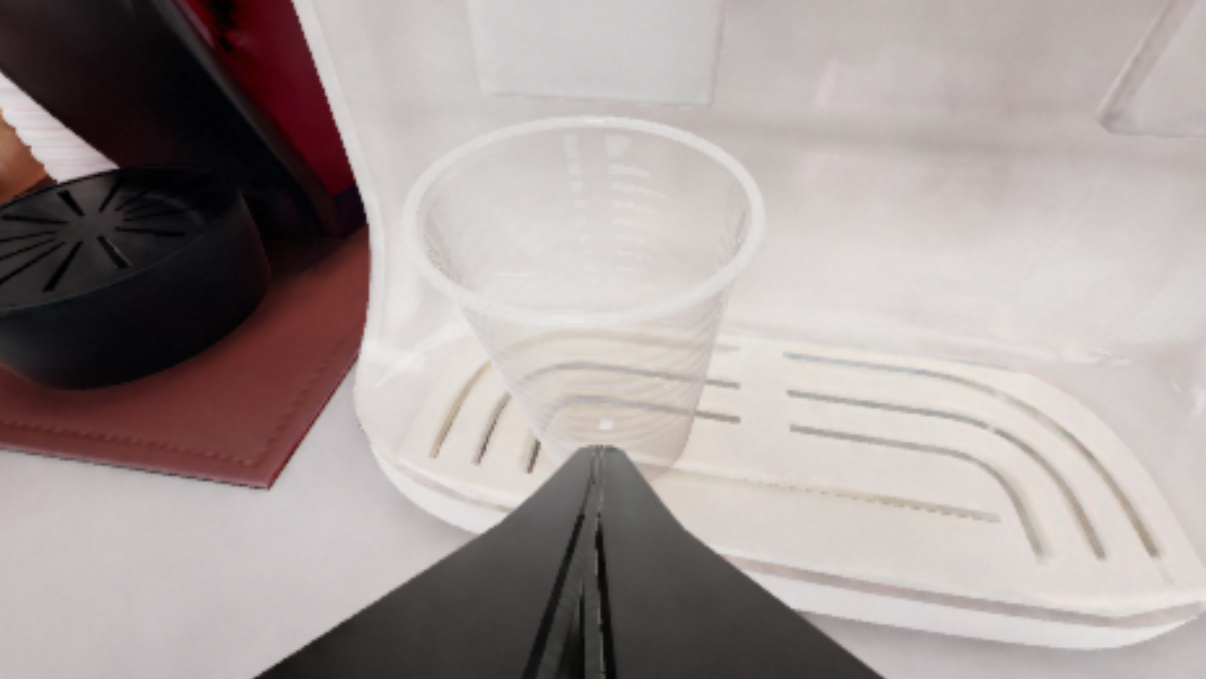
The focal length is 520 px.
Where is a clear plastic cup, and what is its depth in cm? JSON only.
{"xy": [528, 238], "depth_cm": 13.8}
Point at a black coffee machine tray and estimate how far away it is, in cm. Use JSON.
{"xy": [71, 279], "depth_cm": 18.4}
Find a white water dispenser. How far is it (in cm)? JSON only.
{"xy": [773, 386], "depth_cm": 16.6}
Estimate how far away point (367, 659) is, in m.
0.03
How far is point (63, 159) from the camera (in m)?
0.29
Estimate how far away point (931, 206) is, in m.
0.17
